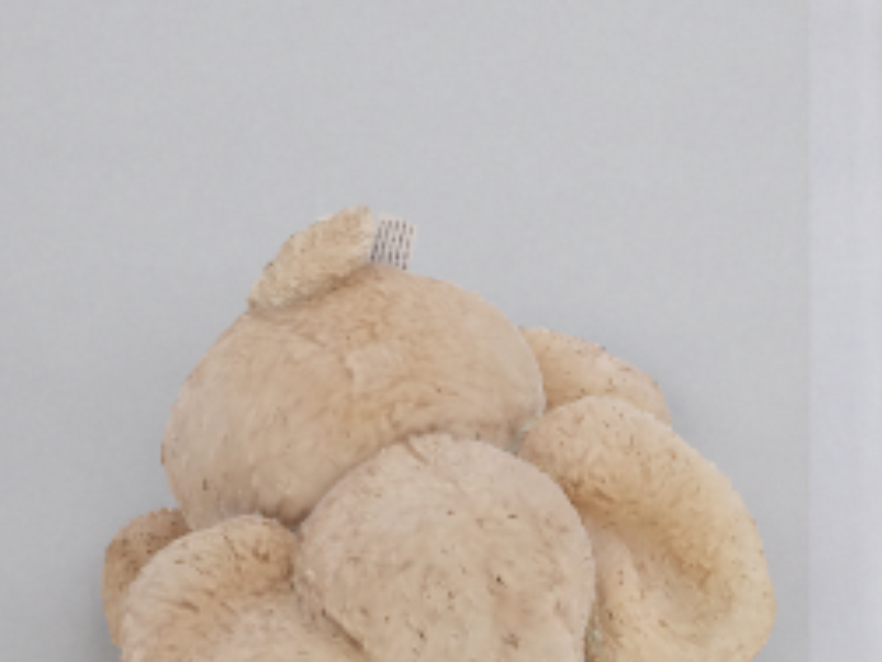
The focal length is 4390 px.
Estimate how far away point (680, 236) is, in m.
1.747
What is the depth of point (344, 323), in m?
1.559
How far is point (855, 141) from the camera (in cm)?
178.2
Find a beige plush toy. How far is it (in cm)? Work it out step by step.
Pixel: (456, 534)
Opposite edges: (105, 599), (664, 400)
Size in pixels = √((664 − 105)² + (599 − 400)²) = 593 px
Actual size ≈ 21.8 cm
Distance = focal length × actual size ÷ size in pixels = 4390 × 21.8 ÷ 593 = 161.4 cm
